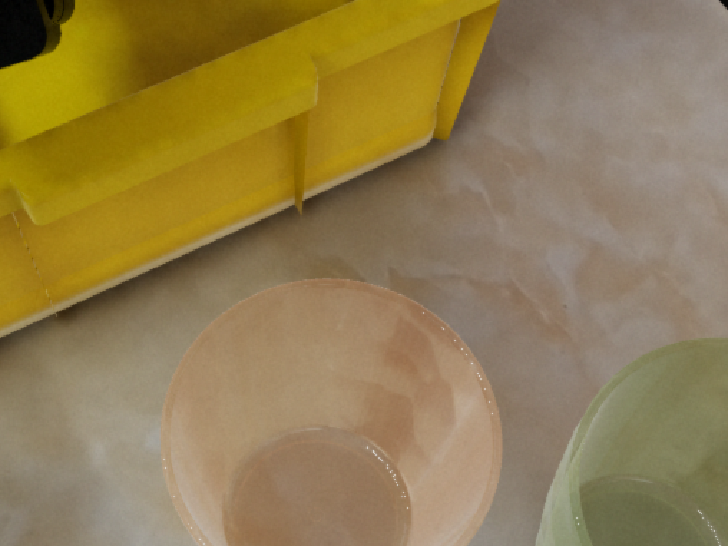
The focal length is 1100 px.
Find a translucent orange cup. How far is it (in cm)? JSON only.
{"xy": [333, 404], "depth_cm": 34.7}
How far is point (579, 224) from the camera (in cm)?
39.6
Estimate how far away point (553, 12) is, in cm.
43.3
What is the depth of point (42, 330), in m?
0.38
